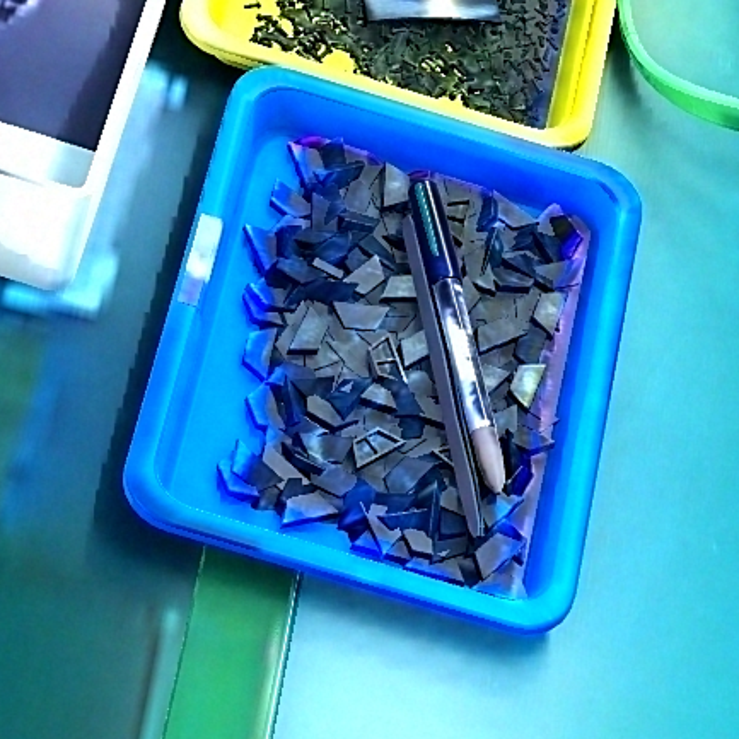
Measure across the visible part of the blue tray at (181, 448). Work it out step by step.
True size ≈ 17.8 cm
Edges: (176, 286), (607, 409)
Size in pixels = √((607 − 176)² + (409 − 286)²) = 448 px
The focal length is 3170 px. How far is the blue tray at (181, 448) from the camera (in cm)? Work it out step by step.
Depth = focal length × true size / size in pixels = 3170 × 17.8 / 448 = 126.0 cm
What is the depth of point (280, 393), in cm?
125.9
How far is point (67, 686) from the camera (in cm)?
118.1
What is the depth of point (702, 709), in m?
1.23
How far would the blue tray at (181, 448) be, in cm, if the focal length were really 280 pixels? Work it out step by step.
Depth = focal length × true size / size in pixels = 280 × 17.8 / 448 = 11.1 cm
